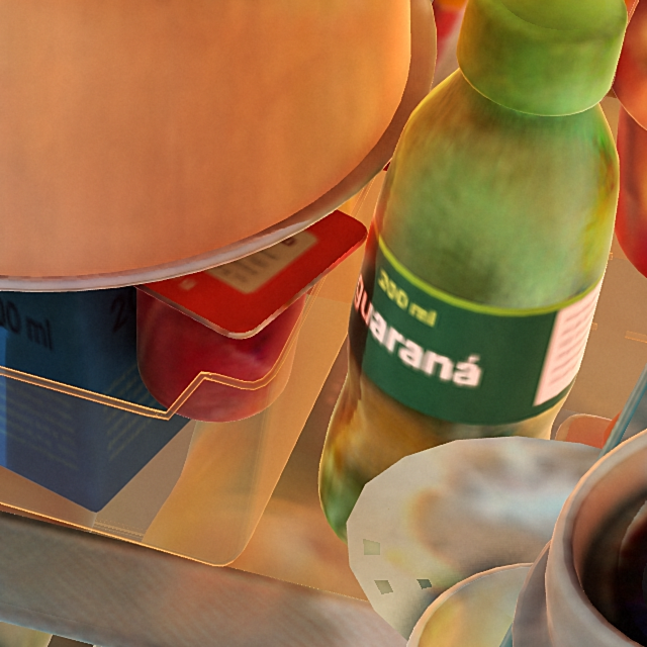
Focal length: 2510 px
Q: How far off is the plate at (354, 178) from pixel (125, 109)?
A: 6.6 centimetres
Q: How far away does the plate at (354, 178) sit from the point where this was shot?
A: 53.2 centimetres
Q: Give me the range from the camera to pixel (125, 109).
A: 48.5 centimetres
